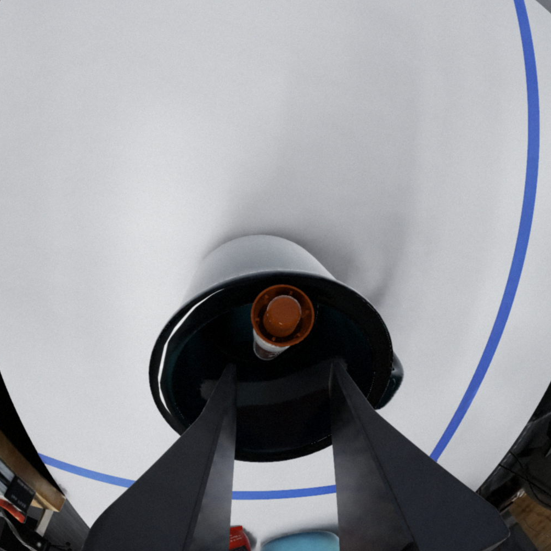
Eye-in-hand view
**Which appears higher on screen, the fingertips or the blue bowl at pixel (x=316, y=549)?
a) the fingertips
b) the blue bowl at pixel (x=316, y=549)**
a

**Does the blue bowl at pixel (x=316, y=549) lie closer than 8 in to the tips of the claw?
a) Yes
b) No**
b

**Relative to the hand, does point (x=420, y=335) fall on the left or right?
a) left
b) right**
b

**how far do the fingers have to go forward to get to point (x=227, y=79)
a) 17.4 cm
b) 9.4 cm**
b

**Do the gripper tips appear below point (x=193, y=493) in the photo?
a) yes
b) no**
b

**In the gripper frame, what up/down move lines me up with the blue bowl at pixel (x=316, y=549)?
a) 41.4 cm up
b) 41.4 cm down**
b

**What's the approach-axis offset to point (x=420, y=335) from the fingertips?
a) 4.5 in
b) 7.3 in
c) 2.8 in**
a

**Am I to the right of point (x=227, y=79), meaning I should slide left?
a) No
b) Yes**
b

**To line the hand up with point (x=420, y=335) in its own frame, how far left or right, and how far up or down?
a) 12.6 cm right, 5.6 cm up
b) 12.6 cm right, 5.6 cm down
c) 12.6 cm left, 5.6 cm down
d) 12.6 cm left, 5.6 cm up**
b

